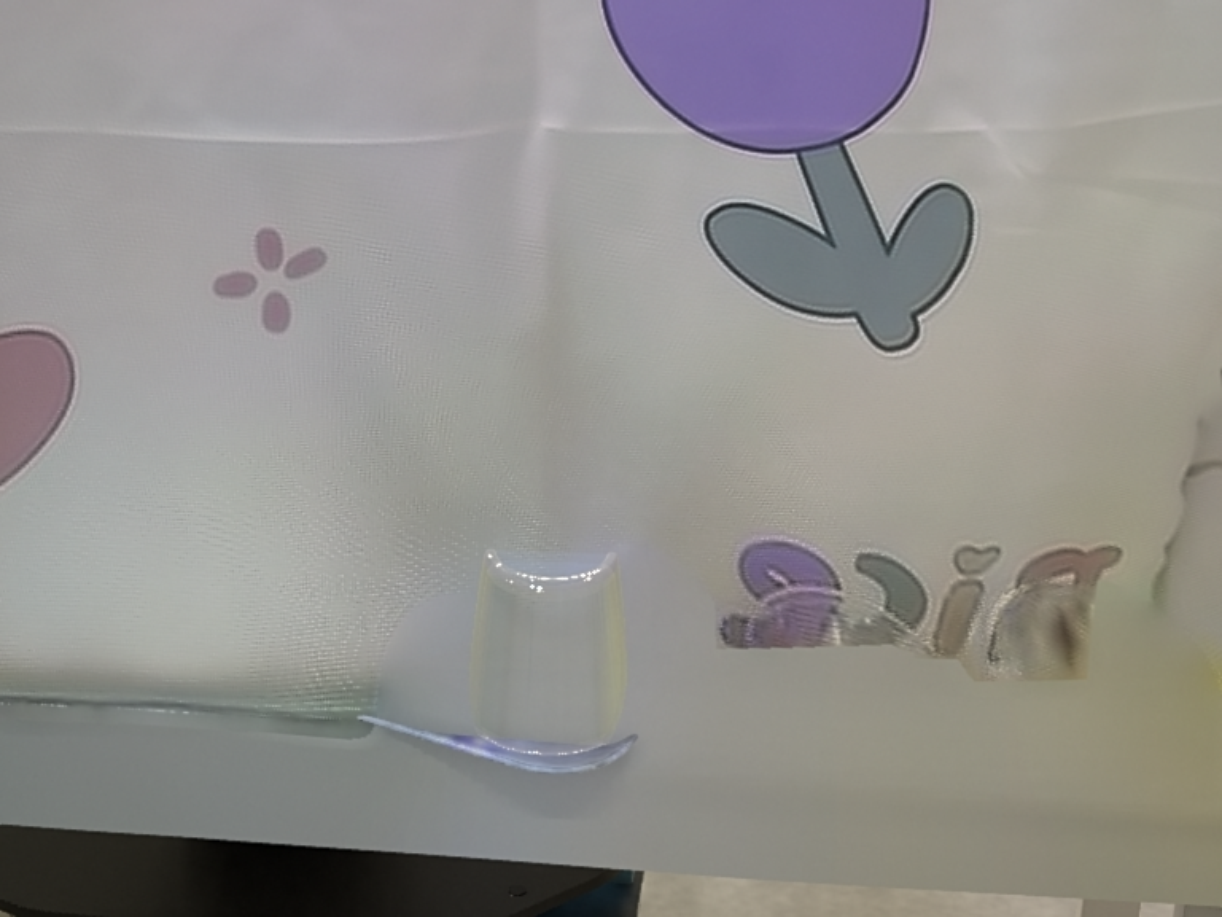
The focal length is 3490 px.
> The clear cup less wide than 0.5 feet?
Yes
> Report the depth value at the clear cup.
About 5.3 feet
